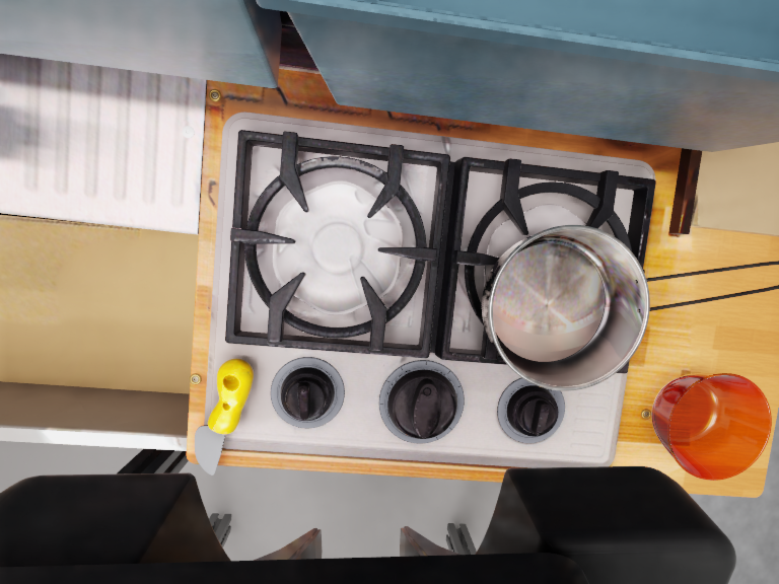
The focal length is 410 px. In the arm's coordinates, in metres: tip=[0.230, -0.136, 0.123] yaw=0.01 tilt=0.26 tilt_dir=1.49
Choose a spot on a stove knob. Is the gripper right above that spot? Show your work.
Stove knob: at (530, 405)
Going straight down, the gripper lands at: (359, 390)
Error right in the image ≈ 0.121 m
Error up in the image ≈ -0.008 m
Image right, in the arm's axes = (cos(yaw), sin(yaw)) = (cos(0.01), sin(0.01)) = (1.000, 0.010)
Image up, in the arm's axes = (-sin(yaw), cos(yaw)) = (-0.010, 1.000)
Move = error right * image right + error up * image up = 0.121 * (1.000, 0.010) + (-0.008) * (-0.010, 1.000) = (0.121, -0.007) m
Goal = tip + move = (0.230, -0.136) + (0.121, -0.007) = (0.351, -0.143) m
Length of the move = sqrt(0.121^2 + (-0.007)^2) = 0.121 m
Lined up (within 0.02 m)? 0.121 >= 0.02, so no
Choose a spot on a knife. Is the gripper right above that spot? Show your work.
Knife: at (236, 396)
Going straight down, the gripper lands at: (359, 390)
Error right in the image ≈ -0.081 m
Error up in the image ≈ 0.004 m
Image right, in the arm's axes = (cos(yaw), sin(yaw)) = (cos(0.01), sin(0.01)) = (1.000, 0.010)
Image up, in the arm's axes = (-sin(yaw), cos(yaw)) = (-0.010, 1.000)
Move = error right * image right + error up * image up = -0.081 * (1.000, 0.010) + 0.004 * (-0.010, 1.000) = (-0.081, 0.003) m
Goal = tip + move = (0.230, -0.136) + (-0.081, 0.003) = (0.149, -0.133) m
Length of the move = sqrt((-0.081)^2 + 0.003^2) = 0.081 m
Lined up (within 0.02 m)? 0.081 >= 0.02, so no
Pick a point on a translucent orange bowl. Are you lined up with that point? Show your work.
Translucent orange bowl: at (702, 406)
Going straight down, the gripper lands at: (359, 390)
Error right in the image ≈ 0.265 m
Error up in the image ≈ -0.018 m
Image right, in the arm's axes = (cos(yaw), sin(yaw)) = (cos(0.01), sin(0.01)) = (1.000, 0.010)
Image up, in the arm's axes = (-sin(yaw), cos(yaw)) = (-0.010, 1.000)
Move = error right * image right + error up * image up = 0.265 * (1.000, 0.010) + (-0.018) * (-0.010, 1.000) = (0.265, -0.015) m
Goal = tip + move = (0.230, -0.136) + (0.265, -0.015) = (0.495, -0.151) m
Length of the move = sqrt(0.265^2 + (-0.015)^2) = 0.265 m
Lined up (within 0.02 m)? 0.265 >= 0.02, so no
